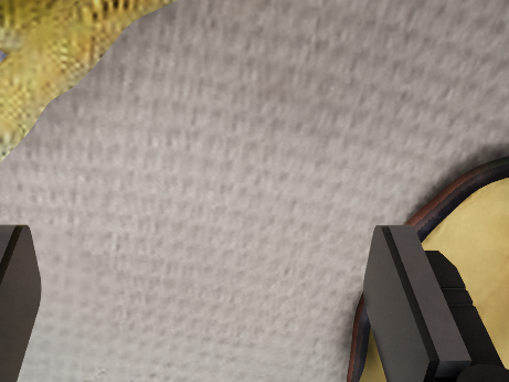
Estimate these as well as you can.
Question: Does the ray from the fingers go within 0.05 meters of the point at x=494, y=61? Reply YES or NO.
Answer: NO

Question: What side-to-side motion aligns the claw with the point at x=301, y=6, in m? Count left as positive.
Answer: -0.033

Question: how much further does the gripper need to advance to be level with the point at x=494, y=61
Report lengths in m.
Answer: 0.109

Question: Work out how far the point at x=301, y=6 is from the camera's viewpoint. Report lengths in m.
Answer: 0.215

